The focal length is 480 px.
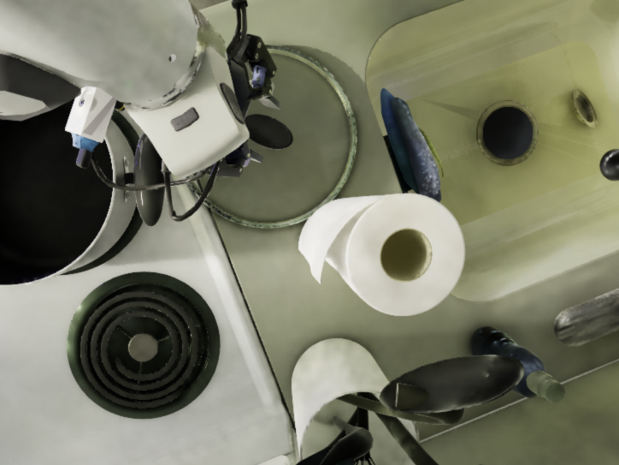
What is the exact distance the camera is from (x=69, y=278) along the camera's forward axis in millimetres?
614

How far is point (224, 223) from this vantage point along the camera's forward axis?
0.618 metres

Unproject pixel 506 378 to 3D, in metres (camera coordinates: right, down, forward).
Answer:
(0.149, 0.110, 0.360)

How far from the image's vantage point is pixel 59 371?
2.033ft

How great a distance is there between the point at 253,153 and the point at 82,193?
0.234m

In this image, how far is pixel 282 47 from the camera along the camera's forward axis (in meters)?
0.597

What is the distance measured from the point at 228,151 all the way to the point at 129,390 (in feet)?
1.448

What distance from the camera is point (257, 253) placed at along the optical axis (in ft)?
2.047

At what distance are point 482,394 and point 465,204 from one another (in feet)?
1.709

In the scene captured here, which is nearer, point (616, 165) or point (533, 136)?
point (616, 165)

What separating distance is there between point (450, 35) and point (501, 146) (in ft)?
0.687

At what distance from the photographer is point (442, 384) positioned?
0.393 m

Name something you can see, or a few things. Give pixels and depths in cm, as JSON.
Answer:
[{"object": "paper towel roll", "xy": [383, 240], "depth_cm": 34.6}, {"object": "black utensil", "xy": [462, 377], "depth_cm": 38.5}]

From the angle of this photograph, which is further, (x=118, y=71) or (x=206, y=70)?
(x=206, y=70)

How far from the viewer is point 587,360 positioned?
0.672 m

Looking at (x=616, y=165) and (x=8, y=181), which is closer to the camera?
(x=616, y=165)

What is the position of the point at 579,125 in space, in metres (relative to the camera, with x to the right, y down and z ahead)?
(0.481, -0.191, 0.846)

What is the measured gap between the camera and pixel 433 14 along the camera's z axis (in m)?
0.642
